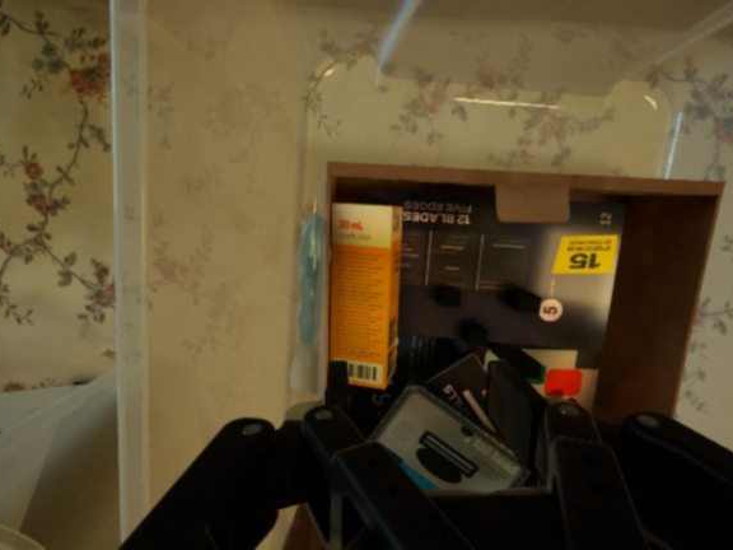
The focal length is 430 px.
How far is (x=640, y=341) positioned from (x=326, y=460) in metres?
0.368

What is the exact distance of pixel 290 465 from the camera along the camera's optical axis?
4.27 inches

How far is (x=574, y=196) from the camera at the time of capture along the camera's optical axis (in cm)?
40.3

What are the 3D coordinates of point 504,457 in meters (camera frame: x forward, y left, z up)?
(0.317, -0.100, -0.133)

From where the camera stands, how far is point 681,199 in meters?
0.341

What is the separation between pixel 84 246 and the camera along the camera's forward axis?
37.9 centimetres

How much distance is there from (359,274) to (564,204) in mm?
147

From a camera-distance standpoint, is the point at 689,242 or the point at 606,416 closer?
the point at 689,242

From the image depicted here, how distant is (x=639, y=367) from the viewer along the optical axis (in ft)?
1.224

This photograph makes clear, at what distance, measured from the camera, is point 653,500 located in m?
0.114

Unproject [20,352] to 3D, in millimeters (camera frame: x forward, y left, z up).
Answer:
(389, 315, -70)

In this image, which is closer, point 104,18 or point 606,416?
point 104,18

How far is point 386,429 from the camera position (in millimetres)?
331

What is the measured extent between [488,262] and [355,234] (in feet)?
0.375

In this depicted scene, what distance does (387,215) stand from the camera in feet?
0.953

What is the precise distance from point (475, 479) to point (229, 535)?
0.277 m

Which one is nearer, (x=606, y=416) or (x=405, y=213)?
(x=405, y=213)

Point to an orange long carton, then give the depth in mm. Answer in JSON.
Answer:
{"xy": [367, 312], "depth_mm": 308}
